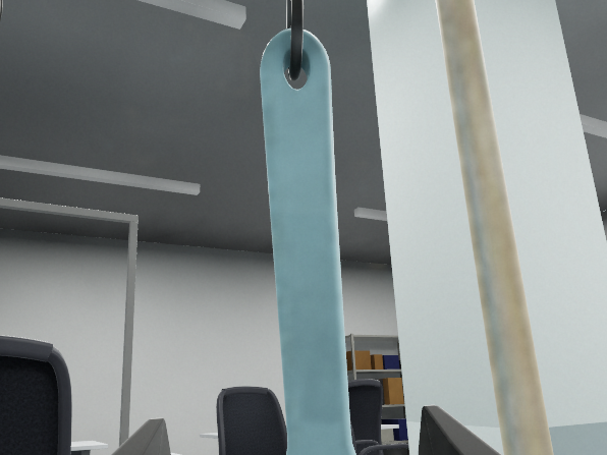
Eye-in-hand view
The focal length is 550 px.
Query: lateral offset of the light blue spatula @ x=305, y=202 from the gripper fingers (meters)?
Result: Right: 0.006 metres
Query: Looking at the gripper, is the wooden hanging rack @ x=474, y=143 off to its left or its right?
Result: Right
Query: how far is pixel x=301, y=447 off the gripper centerline, left or right (meters)?
Result: Right: 0.003 metres
Query: Is 0.4 metres more than the distance from the fingertips to pixel x=472, y=19? Write 1 for yes and 0 for no.
Result: 1
Query: How far must the end effector move forward until its tips are level with the wooden hanging rack @ x=474, y=143 (meters)?
Result: 0.120 metres
Query: camera image wise should i go up or down to be aiming at the wooden hanging rack @ x=474, y=143
Result: Up
Query: How far in front of the tool tip does the light blue spatula @ x=305, y=202 sit along the gripper's axis, ignoring sideways offset (meters)?
Result: 0.071 metres
Query: What's the approach distance from the fingertips to pixel x=301, y=447 (meters)?
Result: 0.026 metres
